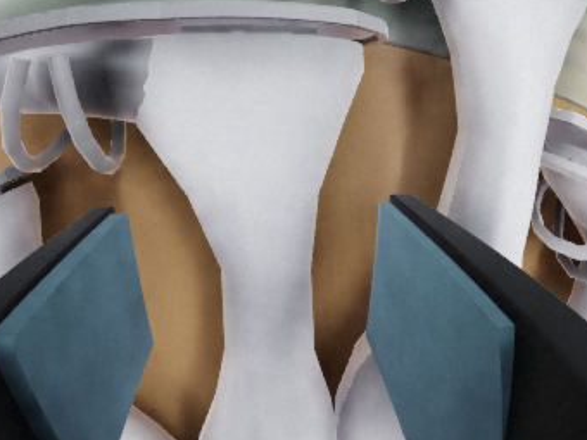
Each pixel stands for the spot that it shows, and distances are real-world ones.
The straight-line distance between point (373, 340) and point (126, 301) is 2 in.
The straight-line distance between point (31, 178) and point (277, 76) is 3 in.
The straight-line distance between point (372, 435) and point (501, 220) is 2 in.
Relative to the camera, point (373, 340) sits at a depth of 3 in.
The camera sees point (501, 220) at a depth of 3 in.
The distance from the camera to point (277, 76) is 2 in.
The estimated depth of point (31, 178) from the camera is 3 in.
